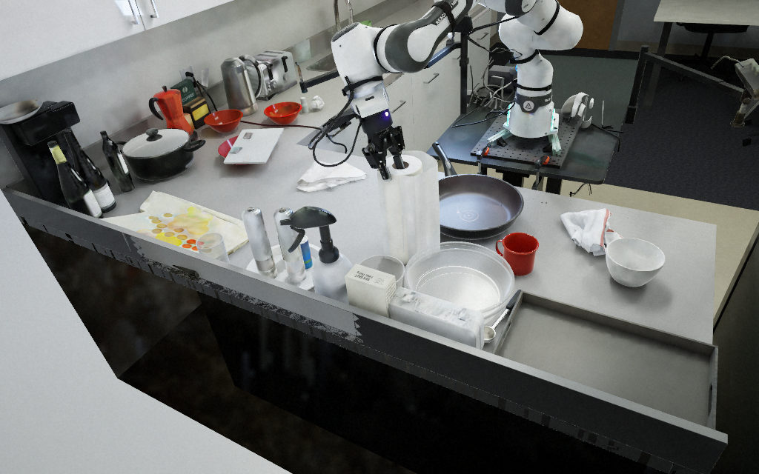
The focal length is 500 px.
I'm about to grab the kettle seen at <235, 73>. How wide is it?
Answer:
Maybe 0.18 m.
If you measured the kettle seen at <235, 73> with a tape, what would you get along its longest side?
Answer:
It's about 0.26 m long.
